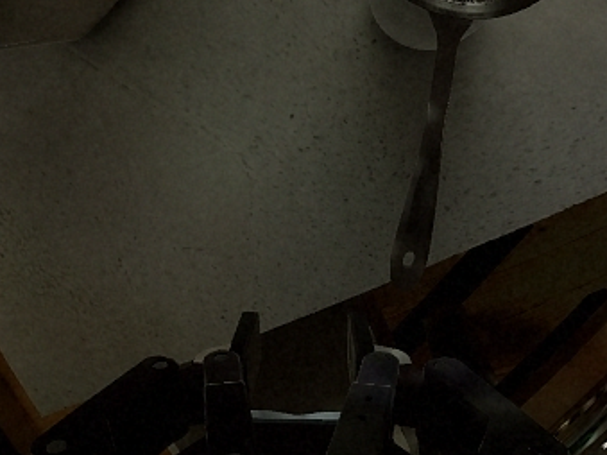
Does the gap between the lens and the mesh strainer seen at column 425, row 188 exceed 0.1 metres? Reply YES or NO.
YES
distance camera point column 217, row 120
0.380 metres
camera distance: point column 167, row 119 less than point column 131, row 412? Reply YES or NO.
NO
